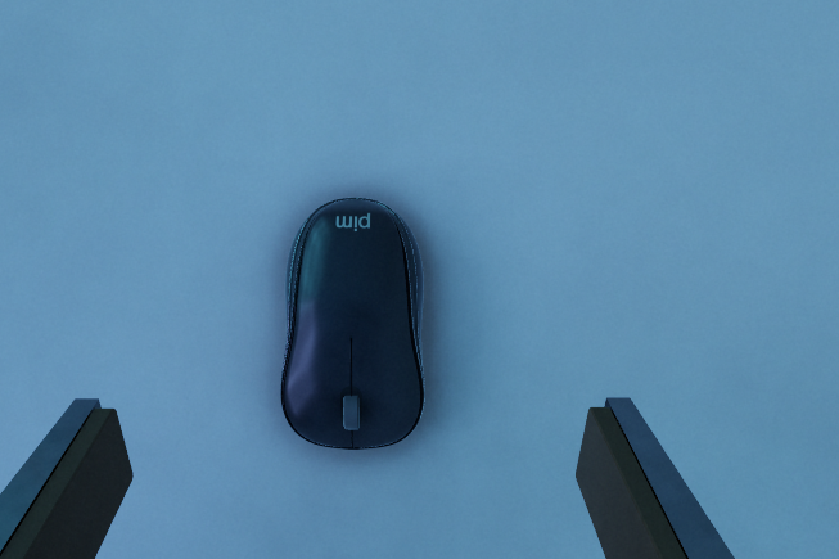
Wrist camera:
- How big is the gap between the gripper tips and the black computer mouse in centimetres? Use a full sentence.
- The Euclidean distance from the gripper fingertips to the black computer mouse is 13.3cm.
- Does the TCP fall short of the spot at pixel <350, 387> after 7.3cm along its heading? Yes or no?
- Yes
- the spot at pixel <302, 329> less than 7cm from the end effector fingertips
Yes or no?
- No
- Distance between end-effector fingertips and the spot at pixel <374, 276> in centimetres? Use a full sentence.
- The gap between the jaw tips and the spot at pixel <374, 276> is about 13.7cm.
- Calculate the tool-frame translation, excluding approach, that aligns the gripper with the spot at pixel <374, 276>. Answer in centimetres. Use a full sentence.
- Aligning the claw with the spot at pixel <374, 276> in the end effector's frame takes 0.2cm right and 3.4cm down.
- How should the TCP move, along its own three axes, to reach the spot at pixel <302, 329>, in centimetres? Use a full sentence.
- The hand-frame displacement from the fingertips to the spot at pixel <302, 329> is 2.5cm left, 5.3cm down and 12.6cm forward.
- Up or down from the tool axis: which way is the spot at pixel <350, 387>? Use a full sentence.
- To aim directly at the spot at pixel <350, 387>, the end effector must shift, in its own frame, down.
